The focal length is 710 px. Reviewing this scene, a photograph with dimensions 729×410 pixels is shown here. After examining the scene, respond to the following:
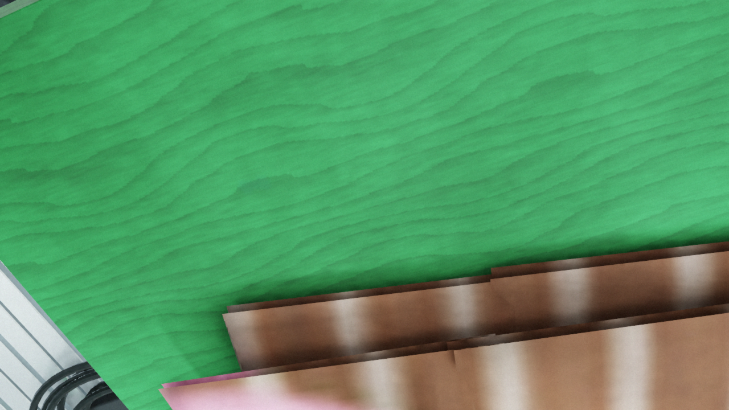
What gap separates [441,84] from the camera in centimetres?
14.0

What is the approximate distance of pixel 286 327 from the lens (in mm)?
163

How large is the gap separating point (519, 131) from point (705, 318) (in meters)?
0.06

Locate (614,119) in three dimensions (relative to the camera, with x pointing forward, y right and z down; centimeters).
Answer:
(14.4, 5.1, -1.7)

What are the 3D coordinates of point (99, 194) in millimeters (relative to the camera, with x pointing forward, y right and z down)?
(153, -57, -2)

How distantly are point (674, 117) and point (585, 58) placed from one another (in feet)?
0.08

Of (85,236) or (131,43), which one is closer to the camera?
(131,43)

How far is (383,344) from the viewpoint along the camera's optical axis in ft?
0.54

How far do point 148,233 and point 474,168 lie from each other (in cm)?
7.3

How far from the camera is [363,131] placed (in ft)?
0.48

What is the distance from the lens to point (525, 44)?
0.14 meters

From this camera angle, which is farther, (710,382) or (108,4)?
(710,382)

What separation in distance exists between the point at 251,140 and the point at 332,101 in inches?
0.75

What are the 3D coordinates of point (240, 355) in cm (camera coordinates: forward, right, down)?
(16.7, -2.9, 3.5)

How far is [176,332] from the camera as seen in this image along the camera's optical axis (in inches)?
6.87

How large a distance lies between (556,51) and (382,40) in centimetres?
3.3

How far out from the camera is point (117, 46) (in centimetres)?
13.5

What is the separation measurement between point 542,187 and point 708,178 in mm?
35

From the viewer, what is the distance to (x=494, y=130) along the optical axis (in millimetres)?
145

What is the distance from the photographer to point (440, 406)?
0.519 ft
